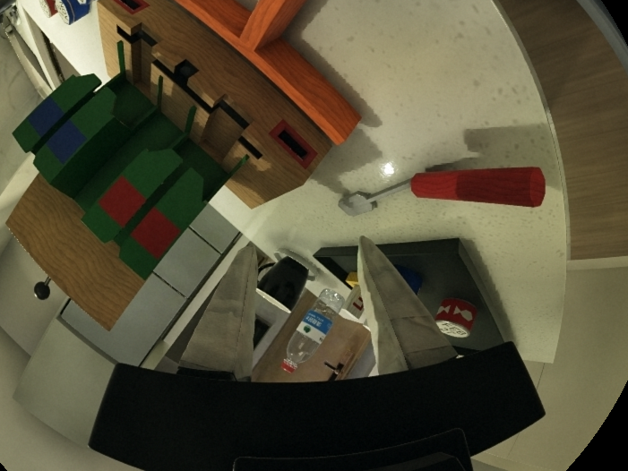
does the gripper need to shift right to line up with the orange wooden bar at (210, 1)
nope
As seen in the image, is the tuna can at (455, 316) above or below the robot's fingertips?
below
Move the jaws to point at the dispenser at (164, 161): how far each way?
10.1 centimeters to the left and 1.7 centimeters up
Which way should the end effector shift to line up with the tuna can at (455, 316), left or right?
right
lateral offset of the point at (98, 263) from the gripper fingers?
19.6 centimeters to the left
